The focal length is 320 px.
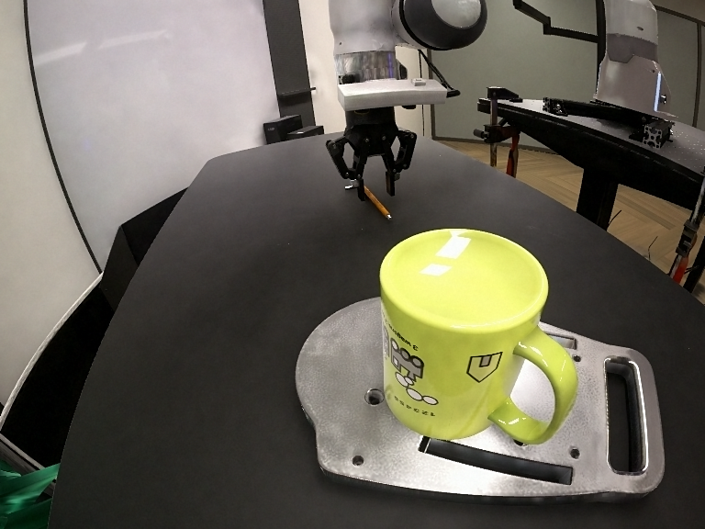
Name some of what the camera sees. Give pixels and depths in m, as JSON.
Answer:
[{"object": "silver metal plate", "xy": [390, 459], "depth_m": 0.162}, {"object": "yellow green cup", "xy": [467, 354], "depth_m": 0.123}]

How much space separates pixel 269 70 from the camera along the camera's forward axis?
4.757 ft

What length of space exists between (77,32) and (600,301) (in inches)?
58.21

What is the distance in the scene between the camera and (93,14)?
2.012ft

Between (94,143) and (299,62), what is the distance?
1262 millimetres

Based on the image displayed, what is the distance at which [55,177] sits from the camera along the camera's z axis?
71.4cm

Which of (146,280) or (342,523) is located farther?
(146,280)

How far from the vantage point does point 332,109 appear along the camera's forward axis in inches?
79.94

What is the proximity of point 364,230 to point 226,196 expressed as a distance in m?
0.359

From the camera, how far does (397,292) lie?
13.9cm

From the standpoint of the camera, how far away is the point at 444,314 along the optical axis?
0.420ft

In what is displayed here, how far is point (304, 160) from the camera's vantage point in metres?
0.801

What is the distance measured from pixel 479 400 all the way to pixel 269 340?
0.646 ft

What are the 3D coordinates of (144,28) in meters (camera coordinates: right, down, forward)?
(-0.790, -0.894, 0.815)

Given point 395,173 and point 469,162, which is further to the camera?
point 469,162

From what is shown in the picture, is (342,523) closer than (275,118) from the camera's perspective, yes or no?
Yes

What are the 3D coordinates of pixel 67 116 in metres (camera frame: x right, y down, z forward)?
(-0.939, -0.489, 0.689)

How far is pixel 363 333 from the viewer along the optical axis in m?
0.251
